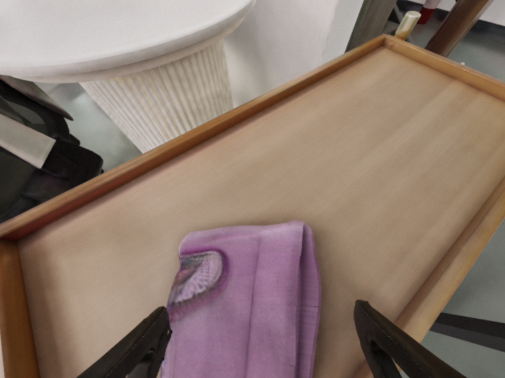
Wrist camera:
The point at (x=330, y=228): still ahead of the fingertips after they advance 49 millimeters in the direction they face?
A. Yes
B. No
A.

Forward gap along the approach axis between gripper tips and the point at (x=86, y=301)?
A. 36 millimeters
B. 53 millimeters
B.

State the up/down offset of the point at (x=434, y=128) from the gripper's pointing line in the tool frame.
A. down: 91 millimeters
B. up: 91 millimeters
B.

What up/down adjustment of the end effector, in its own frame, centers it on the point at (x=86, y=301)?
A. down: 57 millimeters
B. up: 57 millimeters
A.

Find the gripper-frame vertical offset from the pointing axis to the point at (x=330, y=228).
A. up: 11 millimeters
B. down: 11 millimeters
B.

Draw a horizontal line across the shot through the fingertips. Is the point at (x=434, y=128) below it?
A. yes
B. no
B.

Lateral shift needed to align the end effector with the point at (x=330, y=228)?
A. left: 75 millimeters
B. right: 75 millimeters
B.

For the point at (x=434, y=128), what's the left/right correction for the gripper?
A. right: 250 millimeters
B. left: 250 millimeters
A.

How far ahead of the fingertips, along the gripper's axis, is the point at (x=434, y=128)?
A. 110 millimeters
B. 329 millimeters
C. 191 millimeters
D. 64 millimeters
C.

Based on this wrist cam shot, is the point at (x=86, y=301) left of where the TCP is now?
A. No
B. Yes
B.

